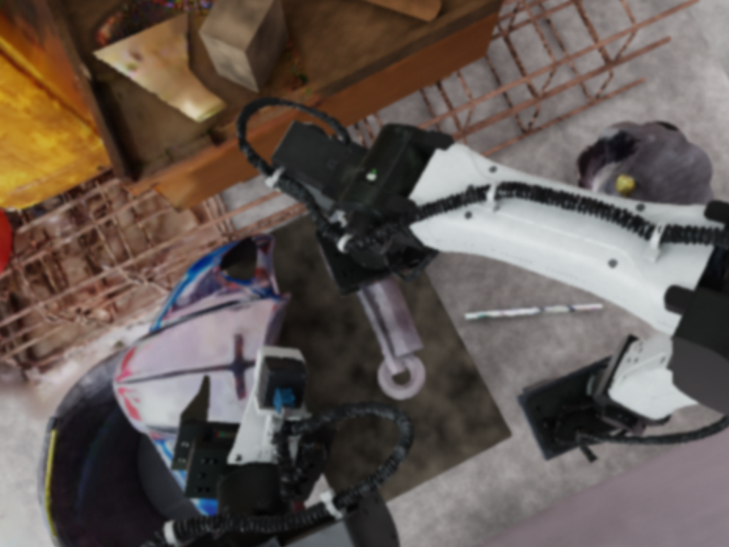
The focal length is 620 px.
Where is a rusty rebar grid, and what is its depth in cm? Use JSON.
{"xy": [229, 215], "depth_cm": 89.9}
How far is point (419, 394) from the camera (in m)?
0.879
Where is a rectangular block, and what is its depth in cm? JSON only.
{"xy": [243, 30], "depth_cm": 59.8}
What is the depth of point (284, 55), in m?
0.680
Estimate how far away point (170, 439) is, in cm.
74.8
